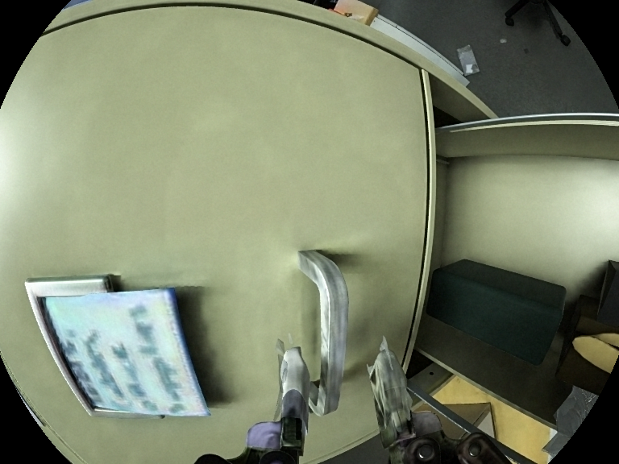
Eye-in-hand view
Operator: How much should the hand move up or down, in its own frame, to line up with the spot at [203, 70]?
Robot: 4.7 inches up
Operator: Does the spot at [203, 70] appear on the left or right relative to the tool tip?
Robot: left
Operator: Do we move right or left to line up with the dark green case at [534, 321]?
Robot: right
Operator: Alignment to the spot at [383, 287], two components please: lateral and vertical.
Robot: 1.3 inches right; 0.0 inches up
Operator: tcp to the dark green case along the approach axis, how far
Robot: approximately 1.6 inches
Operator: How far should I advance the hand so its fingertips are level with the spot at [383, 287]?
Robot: approximately 1.7 inches
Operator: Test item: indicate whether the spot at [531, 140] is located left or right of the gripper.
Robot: right
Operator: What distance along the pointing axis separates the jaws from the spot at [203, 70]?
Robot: approximately 1.4 inches
